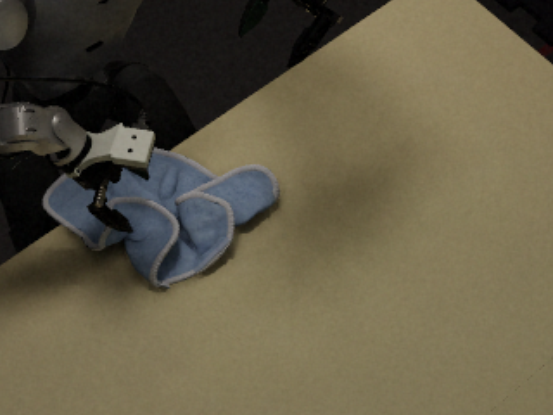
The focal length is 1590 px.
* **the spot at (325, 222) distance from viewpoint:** 225 cm
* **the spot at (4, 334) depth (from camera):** 213 cm
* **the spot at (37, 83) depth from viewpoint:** 227 cm
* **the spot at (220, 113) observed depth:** 332 cm
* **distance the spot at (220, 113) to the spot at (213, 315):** 121 cm
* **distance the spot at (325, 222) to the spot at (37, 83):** 45 cm
